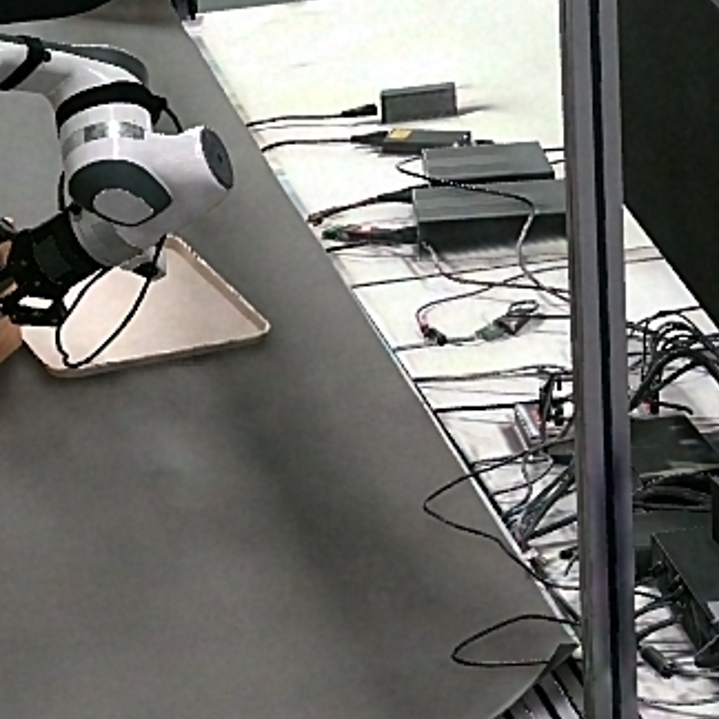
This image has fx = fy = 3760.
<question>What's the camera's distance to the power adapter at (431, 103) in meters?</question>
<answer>Looks like 5.03 m.</answer>
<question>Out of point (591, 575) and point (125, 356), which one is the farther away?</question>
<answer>Point (125, 356), by depth.</answer>
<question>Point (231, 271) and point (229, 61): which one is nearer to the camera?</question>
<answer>It's point (231, 271).</answer>
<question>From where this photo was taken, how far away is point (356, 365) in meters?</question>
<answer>Approximately 4.15 m.</answer>
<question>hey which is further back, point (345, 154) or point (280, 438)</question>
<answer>Point (345, 154) is more distant.</answer>
